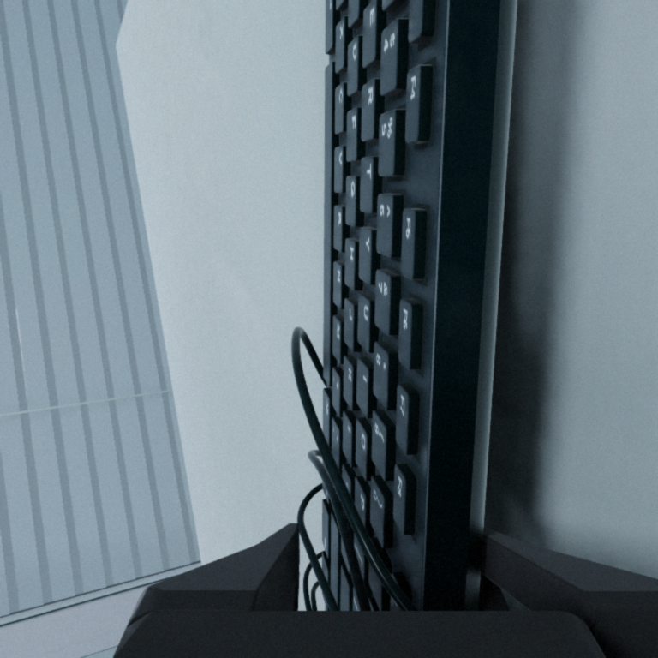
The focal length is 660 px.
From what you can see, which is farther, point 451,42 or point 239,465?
point 239,465

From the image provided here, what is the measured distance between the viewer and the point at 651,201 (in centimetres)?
15.2

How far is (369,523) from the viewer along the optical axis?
0.629ft

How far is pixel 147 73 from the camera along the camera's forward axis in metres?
0.503

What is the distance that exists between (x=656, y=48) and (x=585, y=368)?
0.078m

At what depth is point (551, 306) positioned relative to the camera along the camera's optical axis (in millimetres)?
181

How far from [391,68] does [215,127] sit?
26.1 cm

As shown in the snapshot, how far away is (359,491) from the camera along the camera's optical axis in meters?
0.198

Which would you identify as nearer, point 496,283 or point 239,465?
point 496,283

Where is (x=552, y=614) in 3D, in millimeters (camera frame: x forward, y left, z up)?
(98, -33, -43)

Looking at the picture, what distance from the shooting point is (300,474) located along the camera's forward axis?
1.096 ft

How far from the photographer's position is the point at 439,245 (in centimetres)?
13.2

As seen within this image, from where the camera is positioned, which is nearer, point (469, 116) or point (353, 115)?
point (469, 116)

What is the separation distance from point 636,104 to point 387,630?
5.06 inches

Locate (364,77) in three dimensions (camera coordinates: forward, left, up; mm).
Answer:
(184, -10, 71)

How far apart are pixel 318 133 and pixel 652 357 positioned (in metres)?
0.177

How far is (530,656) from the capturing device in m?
0.091

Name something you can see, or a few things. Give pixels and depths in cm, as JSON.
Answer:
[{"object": "black keyboard", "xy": [414, 305], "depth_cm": 14.1}]
